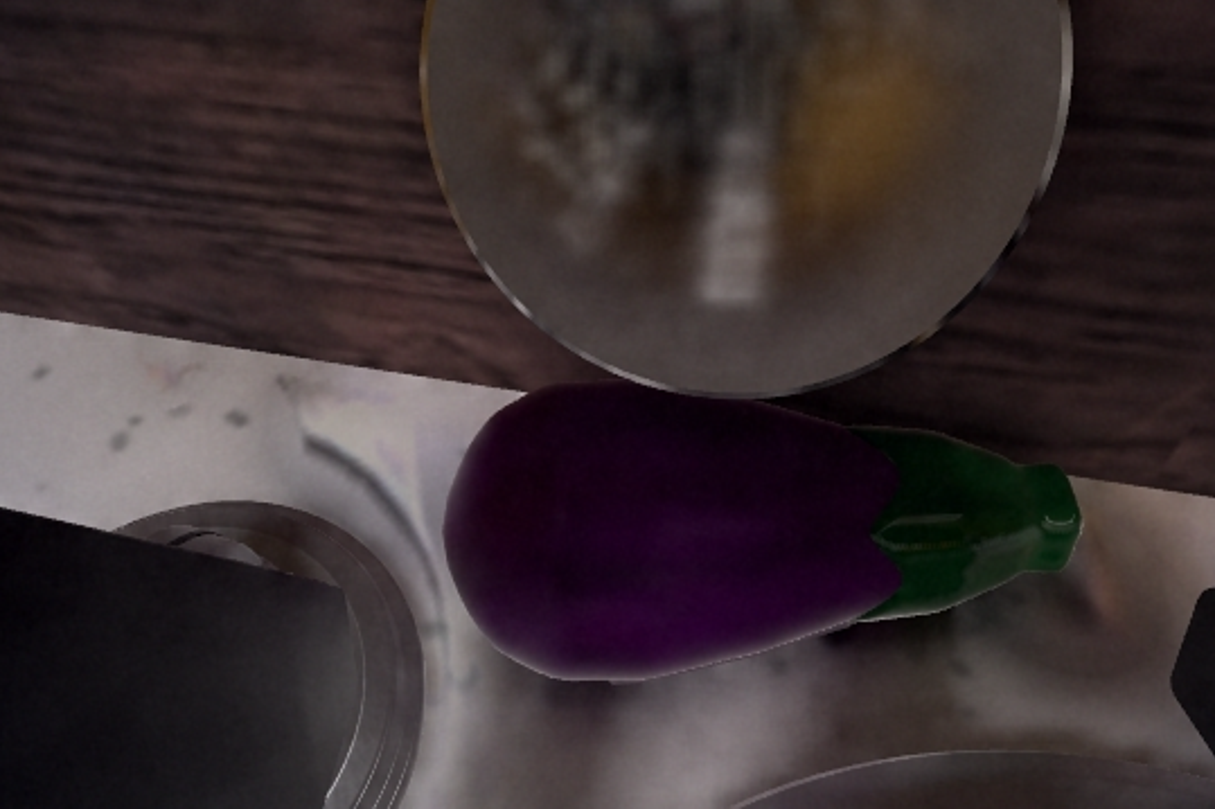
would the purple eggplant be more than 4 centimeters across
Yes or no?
No
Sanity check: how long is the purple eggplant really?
Roughly 6 centimeters
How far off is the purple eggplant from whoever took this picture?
Roughly 10 centimeters
